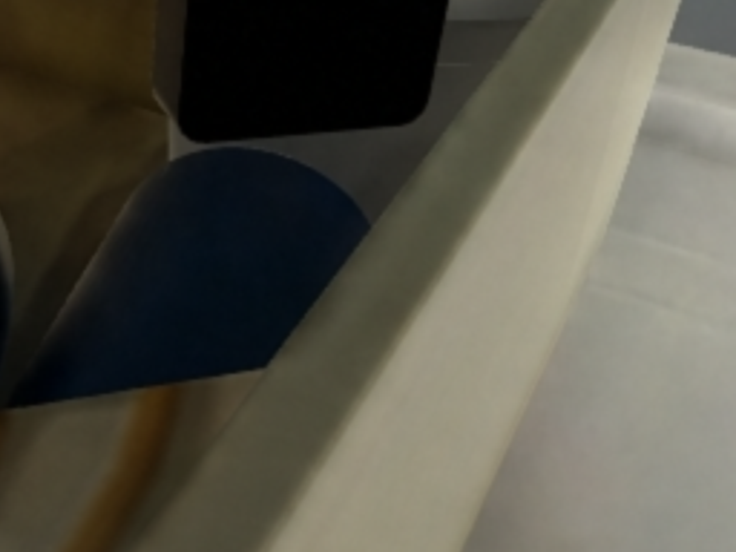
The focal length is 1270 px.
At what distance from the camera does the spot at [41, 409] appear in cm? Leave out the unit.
4.8
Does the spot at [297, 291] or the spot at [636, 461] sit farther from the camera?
spot at [636, 461]
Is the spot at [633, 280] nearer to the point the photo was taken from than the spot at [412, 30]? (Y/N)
N
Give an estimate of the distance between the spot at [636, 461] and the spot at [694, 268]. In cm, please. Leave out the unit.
3.7
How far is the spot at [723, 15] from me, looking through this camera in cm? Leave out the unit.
39.1
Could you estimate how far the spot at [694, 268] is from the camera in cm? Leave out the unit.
16.7
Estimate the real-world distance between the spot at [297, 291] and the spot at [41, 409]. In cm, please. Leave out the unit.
6.0
